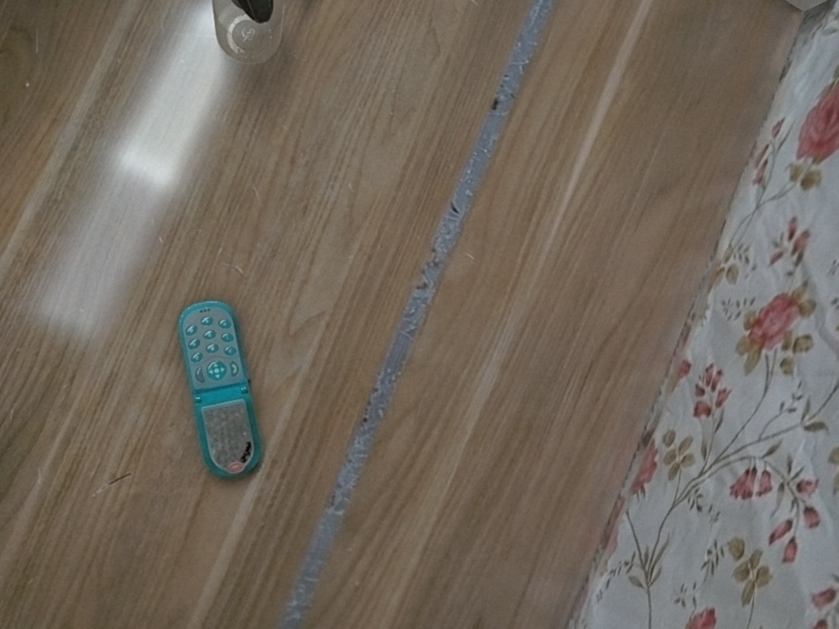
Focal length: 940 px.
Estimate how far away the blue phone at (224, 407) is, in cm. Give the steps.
True span ≈ 16.0 cm
Edges: (204, 301), (237, 475)
Span in the image = √((237 - 204)² + (475 - 301)²) = 177 px
Depth = focal length · true span / span in the image = 940 · 16.0 / 177 = 85.0 cm
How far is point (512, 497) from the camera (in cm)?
93.4
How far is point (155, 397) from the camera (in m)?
0.86
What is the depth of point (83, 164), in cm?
85.0
